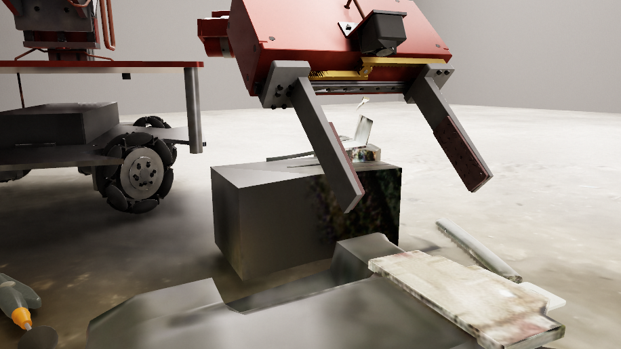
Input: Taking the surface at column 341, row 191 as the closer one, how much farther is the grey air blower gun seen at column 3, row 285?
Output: The grey air blower gun seen at column 3, row 285 is farther by 20 cm.
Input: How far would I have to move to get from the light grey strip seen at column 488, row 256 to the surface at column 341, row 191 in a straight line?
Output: roughly 37 cm
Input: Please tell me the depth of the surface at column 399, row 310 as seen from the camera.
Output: The camera is 22 cm from the surface at column 399, row 310.
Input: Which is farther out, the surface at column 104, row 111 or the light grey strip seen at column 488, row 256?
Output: The surface at column 104, row 111, I'd say.
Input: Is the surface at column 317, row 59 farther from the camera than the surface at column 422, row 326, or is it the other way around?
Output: It would be the surface at column 317, row 59.
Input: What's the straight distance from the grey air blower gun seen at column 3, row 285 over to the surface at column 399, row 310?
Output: Roughly 45 cm in a straight line.
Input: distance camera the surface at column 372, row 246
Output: That's 31 cm.
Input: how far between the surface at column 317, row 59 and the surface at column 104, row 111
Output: Straight line: 74 cm.
